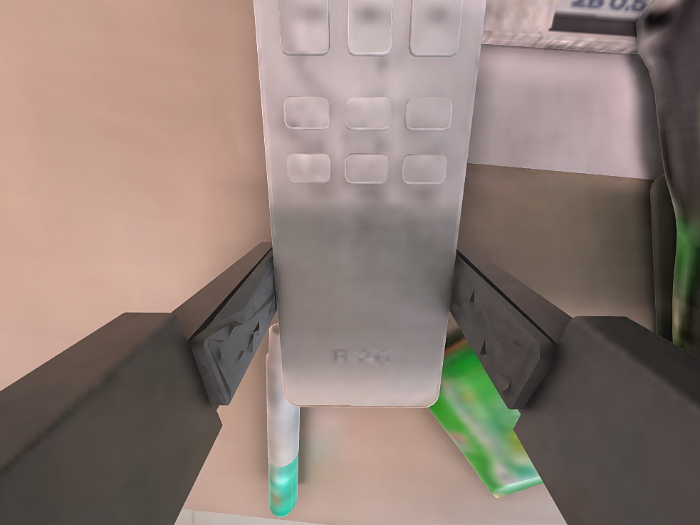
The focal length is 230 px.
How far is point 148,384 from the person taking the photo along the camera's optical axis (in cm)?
2.6

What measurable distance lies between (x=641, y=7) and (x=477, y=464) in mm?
181

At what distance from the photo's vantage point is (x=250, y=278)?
49mm

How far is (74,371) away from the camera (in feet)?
0.073

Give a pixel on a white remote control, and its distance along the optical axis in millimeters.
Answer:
(351,323), 61 millimeters

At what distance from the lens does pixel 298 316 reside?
6.1 centimetres

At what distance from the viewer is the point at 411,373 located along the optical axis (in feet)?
0.210

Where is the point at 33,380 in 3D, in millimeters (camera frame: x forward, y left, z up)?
(21, 29, -11)

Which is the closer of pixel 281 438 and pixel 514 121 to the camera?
pixel 514 121

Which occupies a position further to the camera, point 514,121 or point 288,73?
point 514,121

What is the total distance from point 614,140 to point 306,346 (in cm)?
13.0

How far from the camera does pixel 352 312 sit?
2.36 inches

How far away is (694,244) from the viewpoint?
0.239 ft

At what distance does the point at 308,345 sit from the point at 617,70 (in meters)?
0.137

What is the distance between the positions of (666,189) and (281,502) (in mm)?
208

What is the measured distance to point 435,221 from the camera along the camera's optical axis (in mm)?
54

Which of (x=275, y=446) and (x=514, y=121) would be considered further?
(x=275, y=446)

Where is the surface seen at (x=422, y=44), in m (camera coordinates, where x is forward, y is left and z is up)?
(0.045, -0.015, 0.044)
